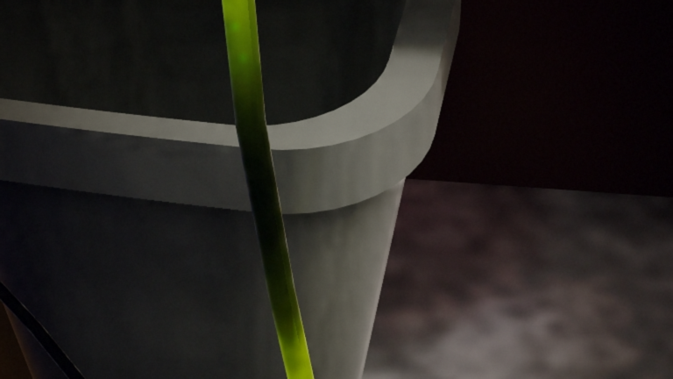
The distance between the camera and pixel (445, 353) comes out to 98.7 cm.
The distance between the camera and pixel (479, 324) comes out to 101.1 cm.
The distance between the camera and pixel (389, 343) comes out to 99.7 cm.
The distance between the camera and pixel (432, 163) comes out to 113.8 cm.
The distance between the camera and pixel (579, 325) comes out to 100.8 cm.
The distance between the camera and pixel (252, 272) comes out to 66.0 cm.
The distance between the camera and pixel (173, 225) comes out to 64.5 cm.
